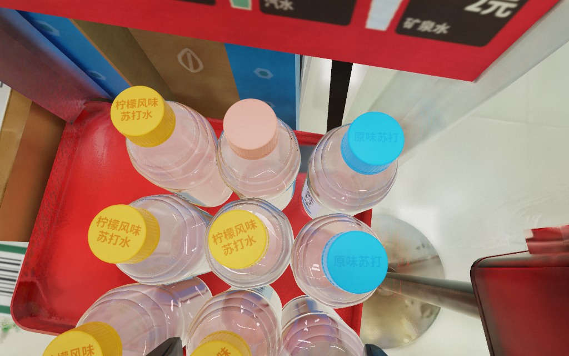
fingertips to pixel (88, 202) under 30 centimetres? Nope.
Pixel (333, 108) sideways from the fingers: how far? Spell it out. Right six centimetres.
From the end effector's own viewpoint, up or down to point at pixel (333, 108)? Up.
How far off is pixel (55, 348) from the hand's fingertips? Spell it out. Thirteen centimetres.
Is pixel (333, 108) still farther away than 20 centimetres along the line the tool tip is pointing? Yep.
